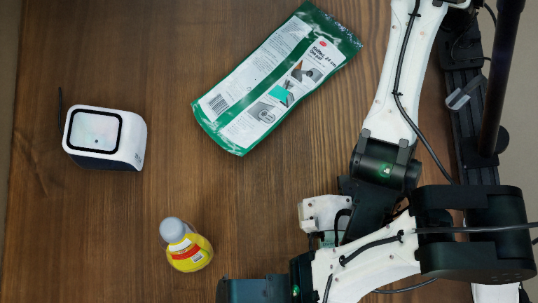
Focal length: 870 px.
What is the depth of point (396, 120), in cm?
106.2
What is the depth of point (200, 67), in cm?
151.4
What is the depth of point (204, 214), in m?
1.403
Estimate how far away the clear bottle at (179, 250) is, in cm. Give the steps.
True size ≈ 6.5 cm
Endpoints: (166, 258), (203, 237)
Size in pixels = √((203 - 166)² + (258 - 237)²) = 43 px
Depth = focal length × true size / size in pixels = 870 × 6.5 / 43 = 131.5 cm
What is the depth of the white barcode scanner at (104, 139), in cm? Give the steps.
True size ≈ 13.6 cm
Endpoints: (63, 134), (145, 145)
Size in pixels = √((145 - 63)² + (145 - 134)²) = 83 px
Depth = focal length × true size / size in pixels = 870 × 13.6 / 83 = 142.6 cm
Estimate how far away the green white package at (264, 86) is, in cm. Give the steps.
True size ≈ 29.8 cm
Endpoints: (210, 136), (340, 19)
Size in pixels = √((340 - 210)² + (136 - 19)²) = 175 px
Depth = focal length × true size / size in pixels = 870 × 29.8 / 175 = 148.1 cm
